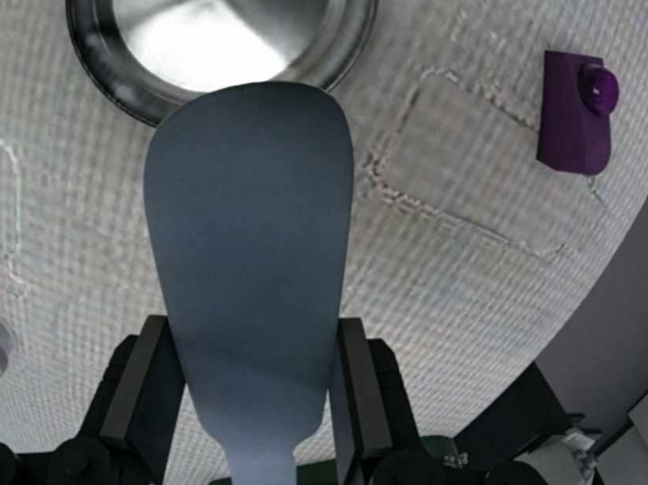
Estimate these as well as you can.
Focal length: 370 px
For a straight-on approach to the purple block at pixel (577, 147), shift the end effector 15.7 cm right and 3.8 cm up.
From the lens, the plate at pixel (235, 6) is about 14.3 cm away.
The left/right displacement of the plate at pixel (235, 6) relative to the tool tip is 1.4 cm left.
In the wrist camera image, the vertical offset of the plate at pixel (235, 6) from the gripper's pointing line is 8.9 cm up.
